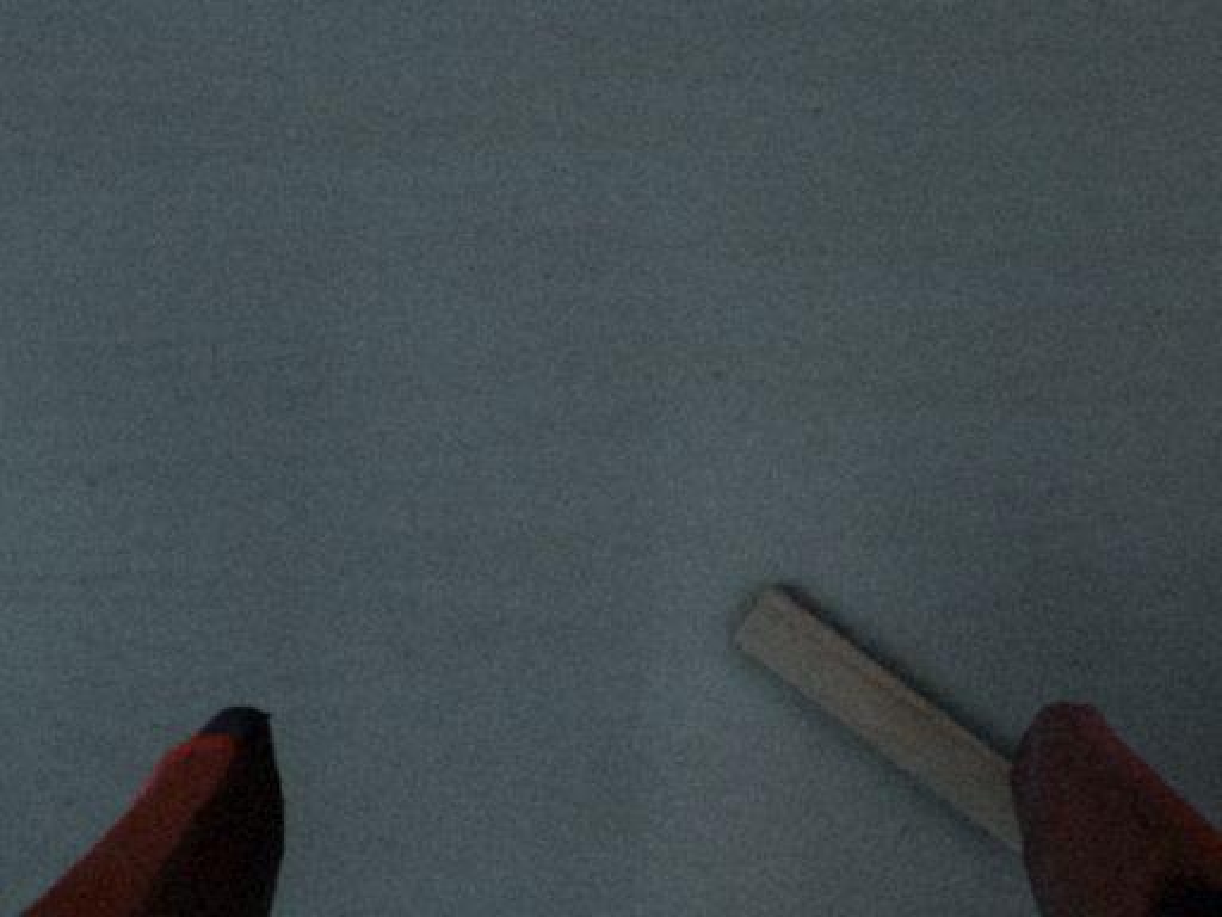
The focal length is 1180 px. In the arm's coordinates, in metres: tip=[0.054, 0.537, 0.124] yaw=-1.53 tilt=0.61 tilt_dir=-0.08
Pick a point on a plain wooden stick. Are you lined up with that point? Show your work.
Plain wooden stick: pixel (900, 741)
Where the gripper would land if lowered straight down: (578, 671)
Error right in the image ≈ 0.080 m
Error up in the image ≈ -0.017 m
Image right, in the arm's axes = (cos(yaw), sin(yaw)) = (cos(-1.53), sin(-1.53)) = (0.041, -0.999)
Image up, in the arm's axes = (-sin(yaw), cos(yaw)) = (0.999, 0.041)
Move = error right × image right + error up × image up = 0.080 × (0.041, -0.999) + (-0.017) × (0.999, 0.041) = (-0.014, -0.081) m
New position = tip + move = (0.054, 0.537) + (-0.014, -0.081) = (0.040, 0.456) m
Distance to move = √((-0.014)² + (-0.081)²) = 0.082 m
Lined up (within 0.02 m)? 0.082 ≥ 0.02, so no
